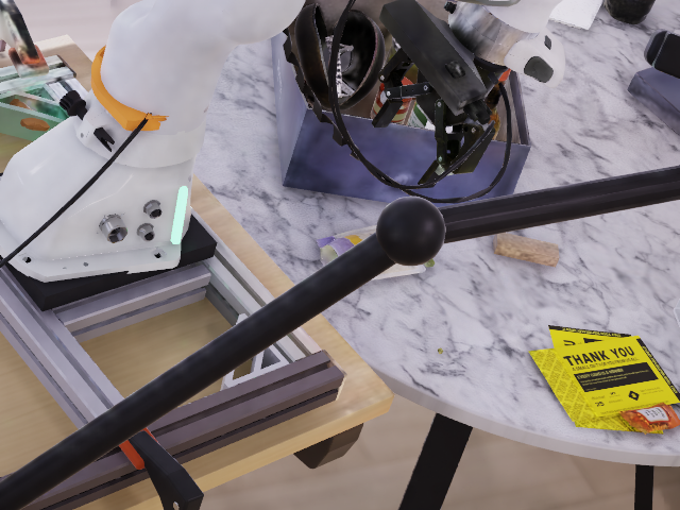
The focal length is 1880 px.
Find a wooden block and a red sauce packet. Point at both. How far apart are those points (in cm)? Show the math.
Wooden block: at (522, 245), depth ≈ 217.6 cm
Red sauce packet: at (650, 423), depth ≈ 201.4 cm
Difference in the image plane ≈ 22.7 cm
Depth difference = 217.6 - 201.4 = 16.2 cm
Straight-line distance = √(difference in the image plane² + depth difference²) = √(22.7² + 16.2²) = 27.9 cm
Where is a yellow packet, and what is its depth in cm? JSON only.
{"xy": [590, 374], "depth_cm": 205.8}
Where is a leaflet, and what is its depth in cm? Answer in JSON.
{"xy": [564, 334], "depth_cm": 210.2}
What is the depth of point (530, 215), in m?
1.42
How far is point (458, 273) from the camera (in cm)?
213.4
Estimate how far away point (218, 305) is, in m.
1.91
